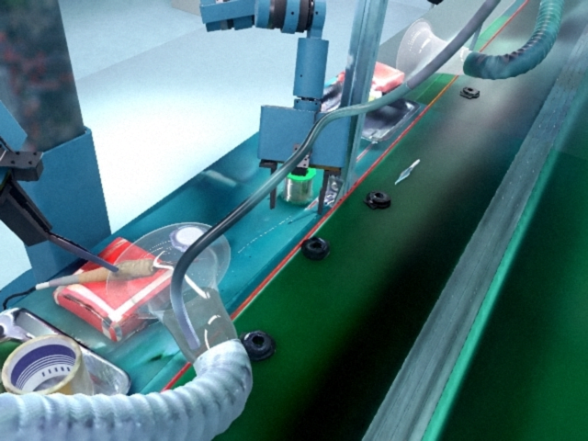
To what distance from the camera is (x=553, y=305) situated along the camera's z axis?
87.7 cm

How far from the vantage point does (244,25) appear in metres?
1.046

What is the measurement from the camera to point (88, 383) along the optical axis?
2.154 ft

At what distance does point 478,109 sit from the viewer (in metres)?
1.409

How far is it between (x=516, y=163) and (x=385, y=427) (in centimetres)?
75.6

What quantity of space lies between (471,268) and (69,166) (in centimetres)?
76.5

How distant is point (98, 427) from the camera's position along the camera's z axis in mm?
443

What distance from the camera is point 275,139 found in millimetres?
834

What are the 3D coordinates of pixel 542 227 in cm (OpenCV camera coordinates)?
(48.9, 1.4, 103.7)

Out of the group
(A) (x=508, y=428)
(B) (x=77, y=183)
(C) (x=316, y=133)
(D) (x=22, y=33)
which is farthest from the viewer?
(B) (x=77, y=183)

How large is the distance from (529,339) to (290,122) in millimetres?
501

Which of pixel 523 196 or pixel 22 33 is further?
pixel 523 196

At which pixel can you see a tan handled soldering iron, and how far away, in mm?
(90, 275), 775 mm

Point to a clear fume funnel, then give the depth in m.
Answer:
[175, 277], 0.526 m

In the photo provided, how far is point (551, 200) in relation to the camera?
1.110 metres

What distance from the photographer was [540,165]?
3.896ft

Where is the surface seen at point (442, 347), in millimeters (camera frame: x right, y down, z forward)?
(218, 187, 776)

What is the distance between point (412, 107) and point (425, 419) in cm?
85.7

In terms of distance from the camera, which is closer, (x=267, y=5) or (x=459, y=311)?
(x=267, y=5)
